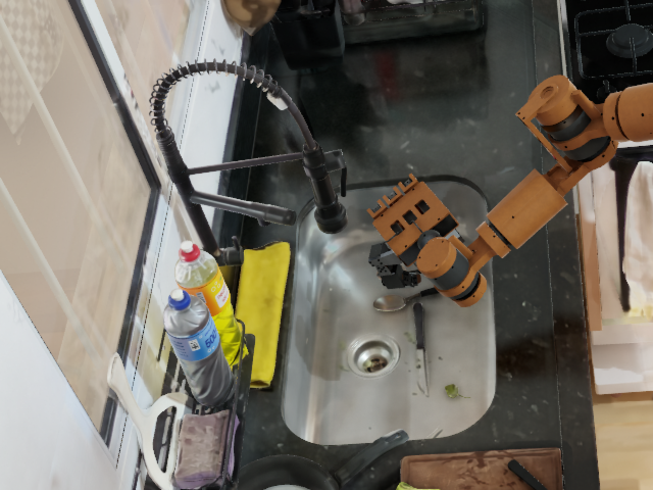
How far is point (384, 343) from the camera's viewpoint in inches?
91.63

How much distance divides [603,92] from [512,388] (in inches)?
25.67

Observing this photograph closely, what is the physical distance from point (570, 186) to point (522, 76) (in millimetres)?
566

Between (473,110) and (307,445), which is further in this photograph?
(473,110)

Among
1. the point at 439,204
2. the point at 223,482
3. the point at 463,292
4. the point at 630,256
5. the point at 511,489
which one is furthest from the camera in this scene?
the point at 630,256

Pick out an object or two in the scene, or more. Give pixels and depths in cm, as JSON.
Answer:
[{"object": "grey detergent bottle", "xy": [201, 366], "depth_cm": 178.2}, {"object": "off-white long-handled utensil", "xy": [183, 404], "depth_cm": 185.5}, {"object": "black rack", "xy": [239, 404], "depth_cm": 185.3}, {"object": "tap", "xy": [191, 198], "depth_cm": 199.1}]

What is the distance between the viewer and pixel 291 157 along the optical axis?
1925mm

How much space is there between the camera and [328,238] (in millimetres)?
2444

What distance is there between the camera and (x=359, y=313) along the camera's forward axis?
2.37 metres

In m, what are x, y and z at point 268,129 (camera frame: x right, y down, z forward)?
(-0.114, -0.230, 2.527)

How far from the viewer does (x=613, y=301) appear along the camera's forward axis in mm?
2702

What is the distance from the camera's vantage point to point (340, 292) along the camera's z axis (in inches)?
94.90

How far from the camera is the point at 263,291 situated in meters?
2.23

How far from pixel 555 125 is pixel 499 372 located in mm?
408

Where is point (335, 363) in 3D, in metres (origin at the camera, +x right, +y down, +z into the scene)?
(0.016, 0.215, 2.300)

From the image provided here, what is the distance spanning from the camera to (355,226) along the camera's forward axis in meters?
2.45

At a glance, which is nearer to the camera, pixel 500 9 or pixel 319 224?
pixel 319 224

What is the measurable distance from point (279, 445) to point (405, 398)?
0.30m
